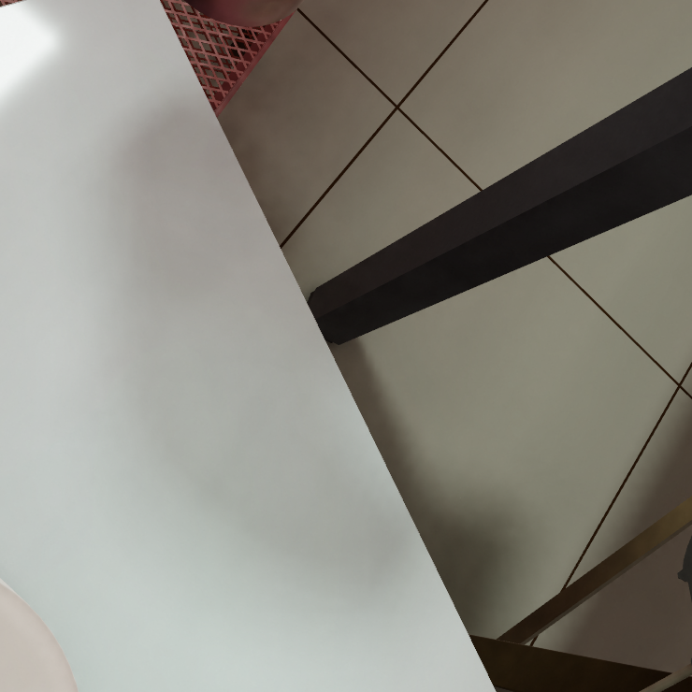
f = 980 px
1. i need the depth for pixel <245, 487>
30 cm
2. i need the depth for pixel <317, 28>
135 cm
3. i need the depth for pixel <611, 532>
140 cm
4. i need the depth for pixel <576, 253>
146 cm
5. i need the depth for pixel <656, 641>
140 cm
6. i need the depth for pixel <647, 218>
153 cm
7. Please estimate how far pixel <245, 487> lies from pixel <656, 641>.
126 cm
